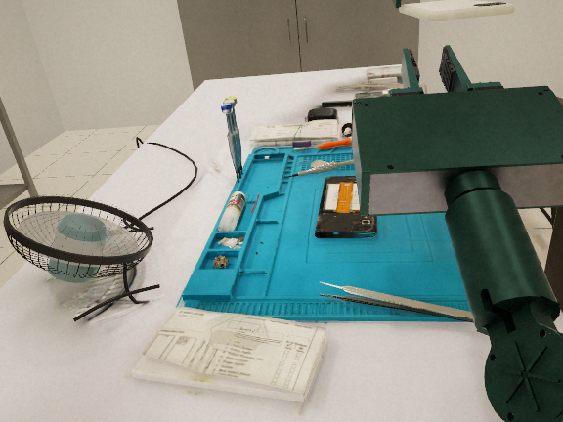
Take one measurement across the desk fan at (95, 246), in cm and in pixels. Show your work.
True span ≈ 12.8 cm
Endpoints: (34, 264), (150, 231)
Span in pixels = √((150 - 34)² + (264 - 231)²) = 121 px
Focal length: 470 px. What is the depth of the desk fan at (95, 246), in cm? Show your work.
Distance = focal length · true span / span in pixels = 470 · 12.8 / 121 = 49.7 cm
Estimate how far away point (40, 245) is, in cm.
44.3
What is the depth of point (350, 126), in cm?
87.4
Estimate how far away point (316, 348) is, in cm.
39.9
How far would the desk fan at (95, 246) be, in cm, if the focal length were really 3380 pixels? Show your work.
Distance = focal length · true span / span in pixels = 3380 · 12.8 / 121 = 357.6 cm
